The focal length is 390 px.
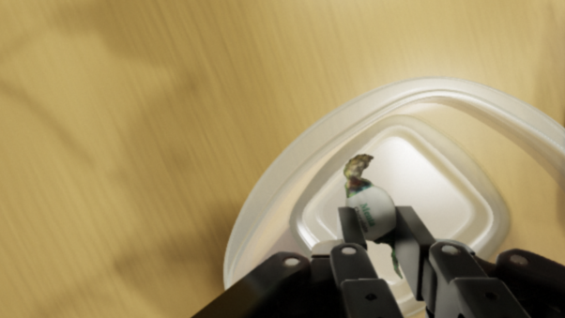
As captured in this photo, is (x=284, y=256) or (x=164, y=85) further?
(x=164, y=85)

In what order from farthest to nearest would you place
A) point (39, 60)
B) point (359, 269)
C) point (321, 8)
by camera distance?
point (39, 60)
point (321, 8)
point (359, 269)

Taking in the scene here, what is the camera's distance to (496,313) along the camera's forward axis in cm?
8.5

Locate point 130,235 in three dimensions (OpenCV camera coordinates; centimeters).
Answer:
(-8.0, 4.1, 20.8)

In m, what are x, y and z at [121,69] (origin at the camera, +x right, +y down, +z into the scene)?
(-0.078, -0.044, 0.190)

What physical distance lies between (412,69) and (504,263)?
9.3 cm

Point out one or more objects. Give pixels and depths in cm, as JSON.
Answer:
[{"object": "candy", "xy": [373, 223], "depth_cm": 16.0}]

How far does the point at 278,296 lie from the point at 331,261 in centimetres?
2.1

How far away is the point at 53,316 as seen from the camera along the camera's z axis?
0.738ft

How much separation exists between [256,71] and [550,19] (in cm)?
13.1

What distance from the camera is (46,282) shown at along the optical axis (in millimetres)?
221

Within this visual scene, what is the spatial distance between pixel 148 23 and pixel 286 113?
0.078 meters

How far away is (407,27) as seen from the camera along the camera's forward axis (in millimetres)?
170

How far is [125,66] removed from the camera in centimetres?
18.9

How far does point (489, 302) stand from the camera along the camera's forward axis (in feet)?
0.293

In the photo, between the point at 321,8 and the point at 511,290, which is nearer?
the point at 511,290

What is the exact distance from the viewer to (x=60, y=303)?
0.730 feet

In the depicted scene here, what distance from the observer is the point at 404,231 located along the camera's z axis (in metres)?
0.150
